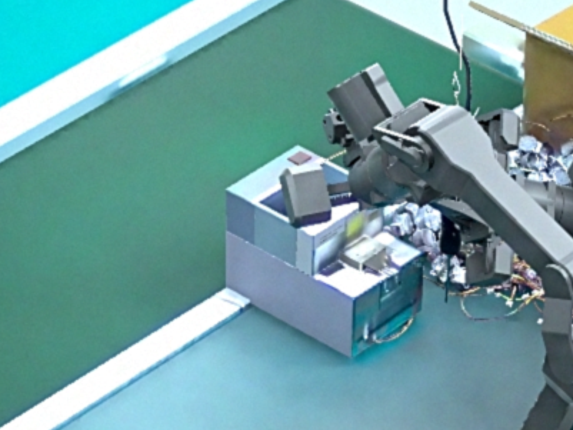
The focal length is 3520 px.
What's the camera's distance to the spot at (497, 53), in metres? Just the number.
4.52
Which is farther away in this picture, the spot at (465, 152) or the spot at (249, 210)?
spot at (249, 210)
Where along the depth axis is the spot at (187, 412), counting from the camera, in metres? Just the number.
3.94
I need to know if the spot at (333, 377) is closer than 9 meters to the camera.
yes
Quick one: depth of the spot at (83, 417), in metres? Just the number.
3.93
